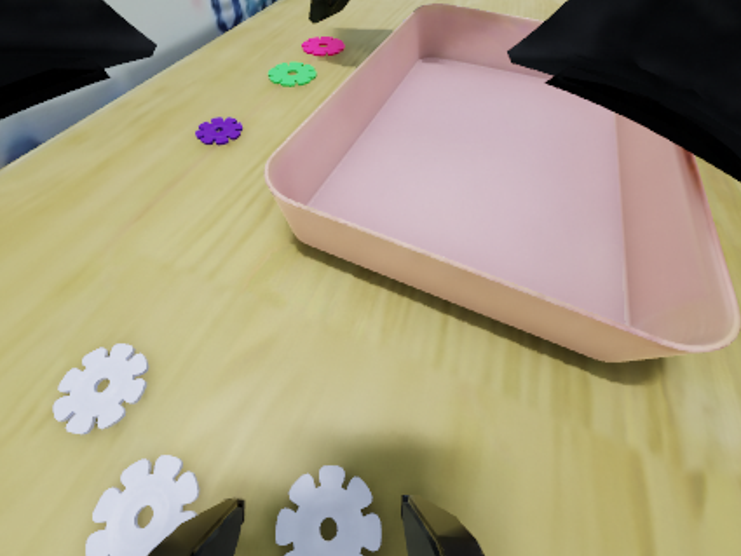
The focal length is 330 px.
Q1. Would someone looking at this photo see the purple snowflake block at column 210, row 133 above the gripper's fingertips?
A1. Yes.

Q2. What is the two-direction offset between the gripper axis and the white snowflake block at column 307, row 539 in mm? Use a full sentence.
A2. For a straight-on approach to the white snowflake block at column 307, row 539, shift the end effector 7 mm left and 20 mm down.

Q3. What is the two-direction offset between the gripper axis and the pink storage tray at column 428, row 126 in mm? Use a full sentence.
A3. For a straight-on approach to the pink storage tray, shift the end effector 63 mm right and 157 mm up.

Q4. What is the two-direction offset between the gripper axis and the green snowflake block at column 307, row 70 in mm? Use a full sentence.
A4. For a straight-on approach to the green snowflake block at column 307, row 70, shift the end effector 29 mm left and 226 mm up.

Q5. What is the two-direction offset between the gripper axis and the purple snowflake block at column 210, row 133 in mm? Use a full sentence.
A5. For a straight-on approach to the purple snowflake block at column 210, row 133, shift the end effector 90 mm left and 150 mm up.

